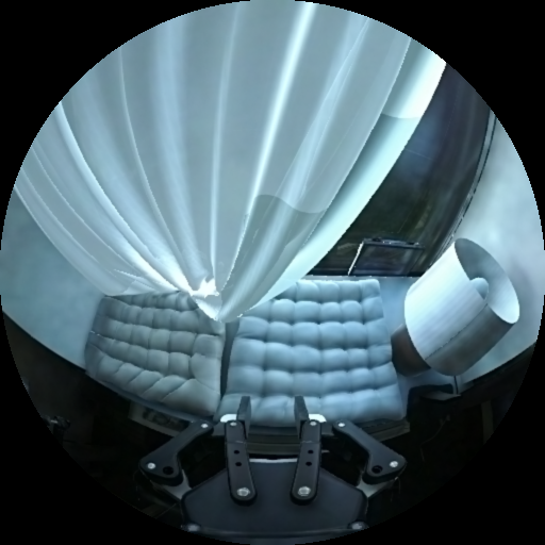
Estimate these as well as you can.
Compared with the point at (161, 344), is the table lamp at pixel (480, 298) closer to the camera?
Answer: yes
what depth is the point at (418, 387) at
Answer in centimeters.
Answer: 33 cm
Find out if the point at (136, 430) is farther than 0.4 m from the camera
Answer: yes
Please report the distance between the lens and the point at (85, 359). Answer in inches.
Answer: 13 in
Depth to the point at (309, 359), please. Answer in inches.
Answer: 15 in
